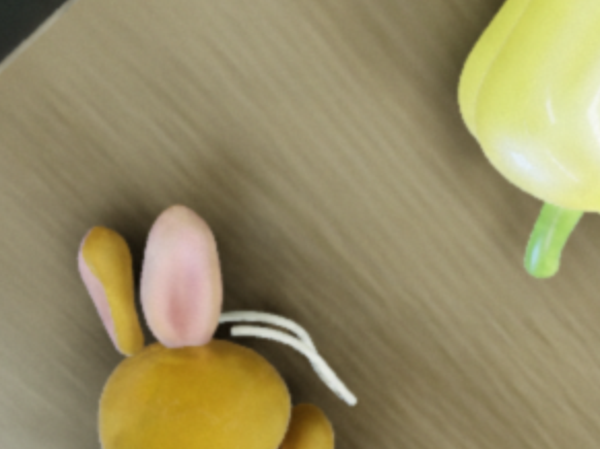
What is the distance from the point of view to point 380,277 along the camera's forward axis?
21.1 centimetres

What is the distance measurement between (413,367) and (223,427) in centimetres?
4.3

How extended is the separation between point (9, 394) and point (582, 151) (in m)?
0.13

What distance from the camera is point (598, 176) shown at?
15.1cm

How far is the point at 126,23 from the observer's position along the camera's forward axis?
0.20m

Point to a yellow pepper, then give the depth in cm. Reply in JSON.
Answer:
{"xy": [592, 108], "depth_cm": 14.9}

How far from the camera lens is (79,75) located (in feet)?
0.65

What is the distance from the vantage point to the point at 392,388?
22.1cm

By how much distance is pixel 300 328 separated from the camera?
8.33 inches

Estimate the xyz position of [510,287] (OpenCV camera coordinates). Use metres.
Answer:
(0.040, 0.012, 0.210)

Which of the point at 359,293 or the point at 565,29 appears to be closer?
the point at 565,29

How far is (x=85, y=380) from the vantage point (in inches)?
8.87

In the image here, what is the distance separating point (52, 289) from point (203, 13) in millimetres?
62

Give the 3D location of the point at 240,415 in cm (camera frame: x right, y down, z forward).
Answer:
(-1.0, 3.3, 19.5)

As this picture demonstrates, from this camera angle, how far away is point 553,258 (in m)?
0.18

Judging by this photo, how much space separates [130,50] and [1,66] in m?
0.02
